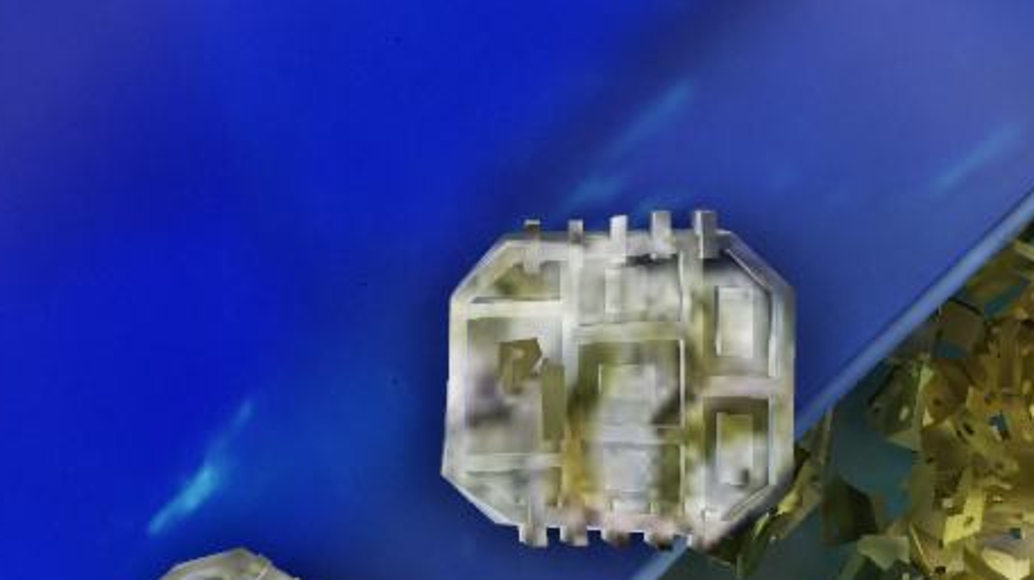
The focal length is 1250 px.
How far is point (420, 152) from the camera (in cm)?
17.9
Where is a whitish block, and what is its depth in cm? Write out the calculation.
Location: (631, 352)
Edge pixels: (449, 367), (793, 389)
Size in pixels = sqrt((793 - 449)^2 + (389 - 367)^2) = 345 px
Real size: about 4.5 cm
Depth = focal length * real size / size in pixels = 1250 * 4.5 / 345 = 16.3 cm
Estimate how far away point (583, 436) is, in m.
0.166
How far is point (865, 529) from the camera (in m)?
0.207
